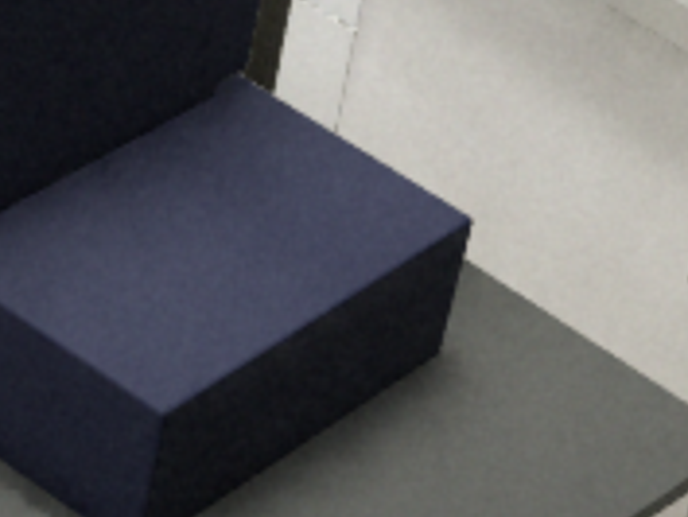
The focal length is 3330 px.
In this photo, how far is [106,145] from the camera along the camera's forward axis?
2.30m

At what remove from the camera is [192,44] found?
232.6 centimetres

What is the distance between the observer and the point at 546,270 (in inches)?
116.48

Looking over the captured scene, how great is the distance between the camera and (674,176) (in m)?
2.82

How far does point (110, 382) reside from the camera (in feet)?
6.96

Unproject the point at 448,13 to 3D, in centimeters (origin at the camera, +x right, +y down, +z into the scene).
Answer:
(9.2, -21.4, 291.5)

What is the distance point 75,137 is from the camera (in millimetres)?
2264

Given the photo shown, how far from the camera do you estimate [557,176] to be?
9.532 feet

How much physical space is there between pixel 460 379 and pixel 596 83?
1.731 ft

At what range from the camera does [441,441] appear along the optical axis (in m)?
2.32

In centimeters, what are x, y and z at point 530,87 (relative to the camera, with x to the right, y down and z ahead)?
(16.1, -14.8, 288.6)

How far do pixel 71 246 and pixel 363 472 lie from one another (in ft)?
0.84
